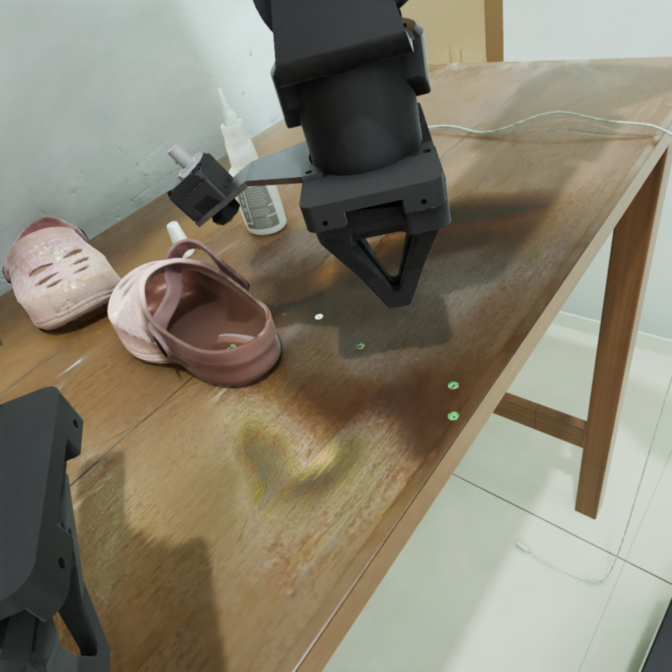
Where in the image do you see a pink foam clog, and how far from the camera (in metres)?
(159, 294), 0.416 metres

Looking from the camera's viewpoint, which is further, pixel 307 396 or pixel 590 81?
pixel 590 81

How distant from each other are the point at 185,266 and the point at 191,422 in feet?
0.359

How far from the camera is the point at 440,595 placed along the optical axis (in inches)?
41.76

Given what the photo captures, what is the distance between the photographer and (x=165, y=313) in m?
0.345

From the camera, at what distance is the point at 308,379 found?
0.327 meters

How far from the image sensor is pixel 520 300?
33.7 cm

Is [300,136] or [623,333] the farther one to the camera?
[623,333]

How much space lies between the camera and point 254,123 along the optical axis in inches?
28.24

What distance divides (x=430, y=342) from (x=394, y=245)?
121 millimetres

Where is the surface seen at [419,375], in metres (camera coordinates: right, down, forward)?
(0.049, 0.023, 0.308)

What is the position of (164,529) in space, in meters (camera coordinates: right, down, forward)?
(-0.089, 0.100, 0.269)

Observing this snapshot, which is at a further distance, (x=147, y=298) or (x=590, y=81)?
(x=590, y=81)

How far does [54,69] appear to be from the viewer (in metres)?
0.517

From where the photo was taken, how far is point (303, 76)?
212 mm

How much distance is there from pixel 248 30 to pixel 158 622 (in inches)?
26.70

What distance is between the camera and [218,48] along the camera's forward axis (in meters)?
0.643

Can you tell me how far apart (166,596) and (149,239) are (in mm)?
376
